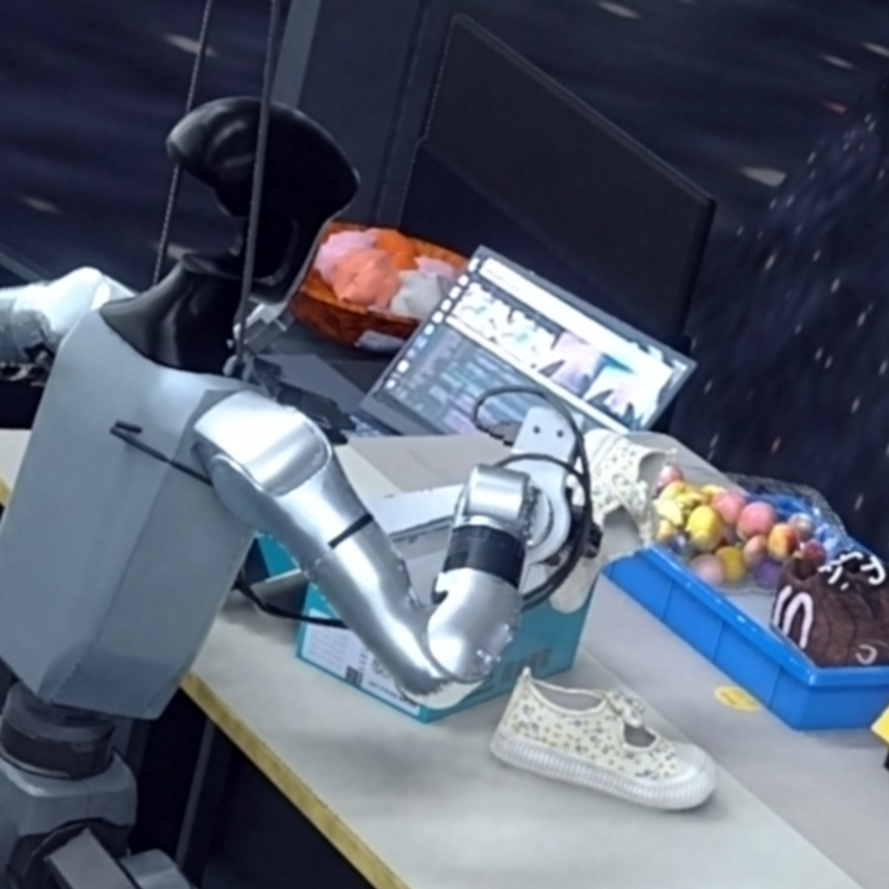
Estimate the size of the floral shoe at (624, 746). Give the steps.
Physical size ≈ 18.1 cm
Opposite edges: (505, 712), (718, 773)
Size in the image = √((718 − 505)² + (773 − 712)²) = 222 px
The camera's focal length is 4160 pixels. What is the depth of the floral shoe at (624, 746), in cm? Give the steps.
Depth = focal length × physical size / size in the image = 4160 × 18.1 / 222 = 339.2 cm
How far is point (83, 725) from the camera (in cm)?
324.3
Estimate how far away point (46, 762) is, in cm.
324.4
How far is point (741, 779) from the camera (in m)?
3.494
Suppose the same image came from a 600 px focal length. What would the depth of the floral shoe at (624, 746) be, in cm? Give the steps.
Depth = focal length × physical size / size in the image = 600 × 18.1 / 222 = 48.9 cm
